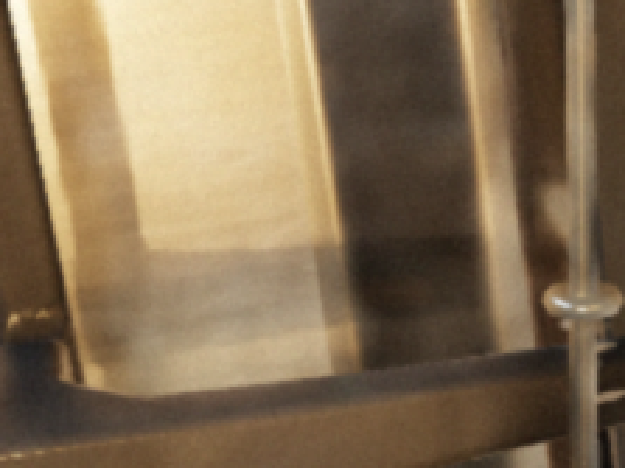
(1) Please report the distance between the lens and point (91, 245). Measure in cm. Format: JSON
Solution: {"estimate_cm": 23.1}
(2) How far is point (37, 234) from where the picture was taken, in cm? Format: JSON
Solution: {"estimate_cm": 18.1}
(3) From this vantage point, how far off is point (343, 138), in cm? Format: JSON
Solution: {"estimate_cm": 23.0}
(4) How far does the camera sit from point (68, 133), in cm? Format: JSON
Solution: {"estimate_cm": 22.7}
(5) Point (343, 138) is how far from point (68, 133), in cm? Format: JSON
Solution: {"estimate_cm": 3.7}
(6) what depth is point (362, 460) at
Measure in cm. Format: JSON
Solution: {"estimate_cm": 16.0}
